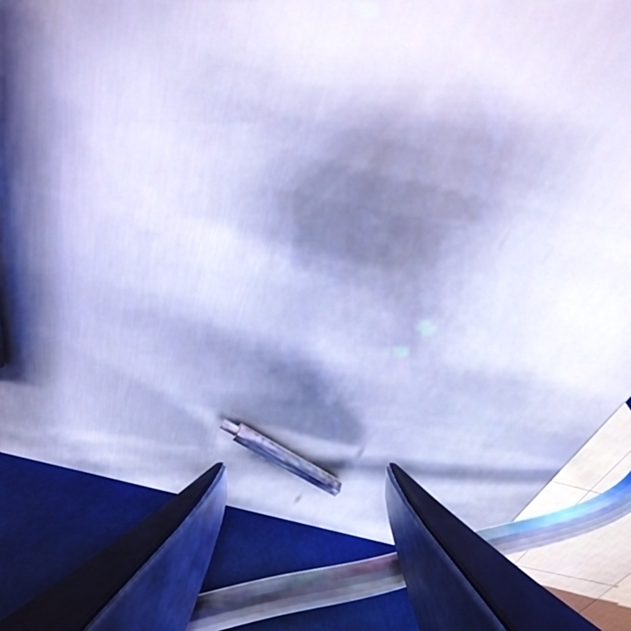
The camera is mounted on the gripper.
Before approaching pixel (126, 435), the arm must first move 0.060 meters to the left and 0.009 meters up.
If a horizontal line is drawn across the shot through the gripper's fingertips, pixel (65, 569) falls below it.
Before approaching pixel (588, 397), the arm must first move 0.091 meters to the right and 0.024 meters up.
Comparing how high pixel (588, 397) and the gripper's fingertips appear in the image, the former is higher.
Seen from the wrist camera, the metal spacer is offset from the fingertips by 0.002 meters to the left.
